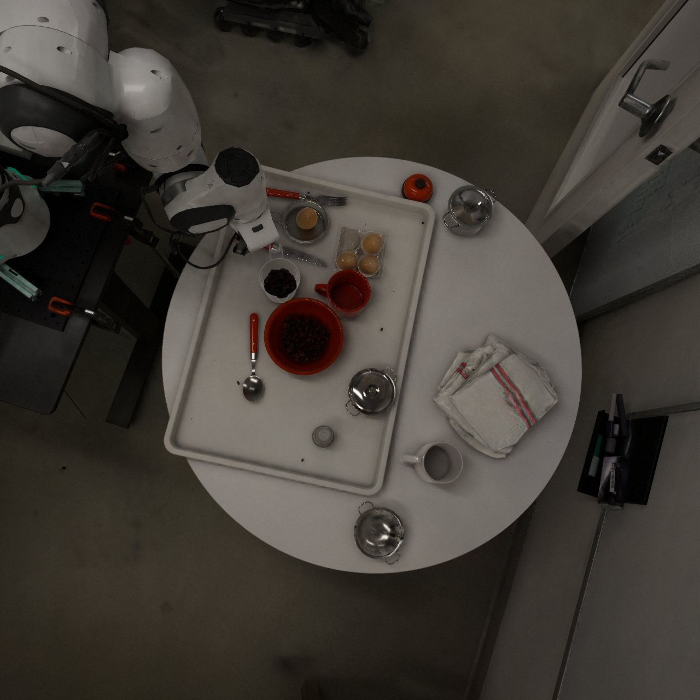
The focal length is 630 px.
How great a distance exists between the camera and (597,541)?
1484 mm

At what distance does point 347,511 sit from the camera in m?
1.29

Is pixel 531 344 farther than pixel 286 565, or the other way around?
pixel 286 565

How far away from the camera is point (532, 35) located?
7.790ft

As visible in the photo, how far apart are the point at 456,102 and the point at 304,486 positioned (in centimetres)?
162.0

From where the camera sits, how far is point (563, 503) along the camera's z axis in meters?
1.77

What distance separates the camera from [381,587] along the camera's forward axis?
77.41 inches

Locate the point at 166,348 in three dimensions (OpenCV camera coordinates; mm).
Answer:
(-386, -4, 1327)

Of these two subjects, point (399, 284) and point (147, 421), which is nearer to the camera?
point (399, 284)

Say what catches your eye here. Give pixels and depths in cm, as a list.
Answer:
- clear measuring cup [264, 278]: 133.5 cm
- red handled spoon [250, 391]: 131.1 cm
- towel [508, 389]: 128.5 cm
- steel colander [368, 521]: 128.5 cm

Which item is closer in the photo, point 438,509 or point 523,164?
point 438,509

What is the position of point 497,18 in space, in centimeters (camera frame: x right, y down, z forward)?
(55.7, -124.9, 237.5)

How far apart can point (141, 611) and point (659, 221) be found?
187.7 centimetres

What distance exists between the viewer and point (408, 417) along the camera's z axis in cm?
134.1

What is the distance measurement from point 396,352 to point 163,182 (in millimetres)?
586

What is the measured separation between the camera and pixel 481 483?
1.33 metres

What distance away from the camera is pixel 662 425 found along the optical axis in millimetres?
1388

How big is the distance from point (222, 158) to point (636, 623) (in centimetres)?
116.4
